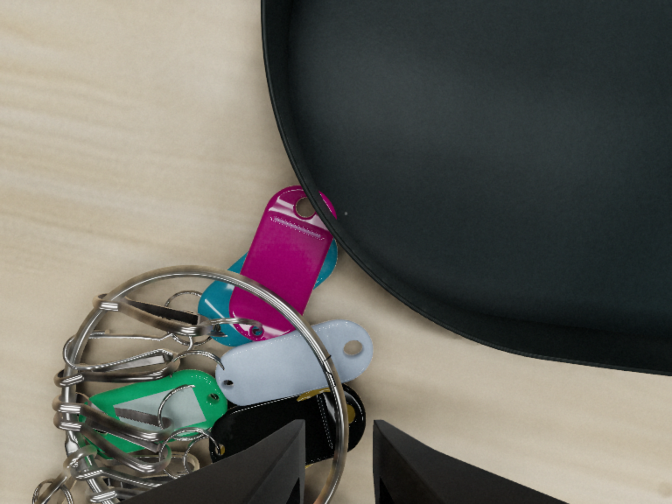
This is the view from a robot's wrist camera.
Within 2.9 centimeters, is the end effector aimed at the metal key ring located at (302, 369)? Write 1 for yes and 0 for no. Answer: 1
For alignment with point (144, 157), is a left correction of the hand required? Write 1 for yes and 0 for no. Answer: 1
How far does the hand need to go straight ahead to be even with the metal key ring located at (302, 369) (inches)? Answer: 0.7 inches.
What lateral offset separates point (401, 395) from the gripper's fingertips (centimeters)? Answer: 2.0 centimeters to the right.
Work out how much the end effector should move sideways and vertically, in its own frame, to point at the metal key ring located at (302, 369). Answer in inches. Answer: 0.4 inches to the left, 0.5 inches up.
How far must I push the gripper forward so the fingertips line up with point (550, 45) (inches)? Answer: 0.7 inches.
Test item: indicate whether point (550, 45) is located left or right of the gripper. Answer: Right.
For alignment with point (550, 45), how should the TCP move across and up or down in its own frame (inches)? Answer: 2.3 inches to the right, 4.1 inches up.
